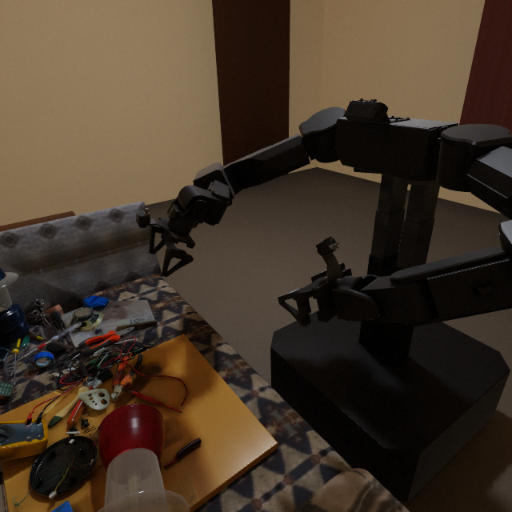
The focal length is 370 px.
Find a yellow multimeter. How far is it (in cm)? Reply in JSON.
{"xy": [23, 443], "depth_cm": 72.3}
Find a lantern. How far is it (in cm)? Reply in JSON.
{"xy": [142, 453], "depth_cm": 64.3}
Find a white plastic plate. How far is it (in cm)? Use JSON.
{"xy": [94, 393], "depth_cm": 86.4}
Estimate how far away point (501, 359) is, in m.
1.217
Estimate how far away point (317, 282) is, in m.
0.653
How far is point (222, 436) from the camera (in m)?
0.777
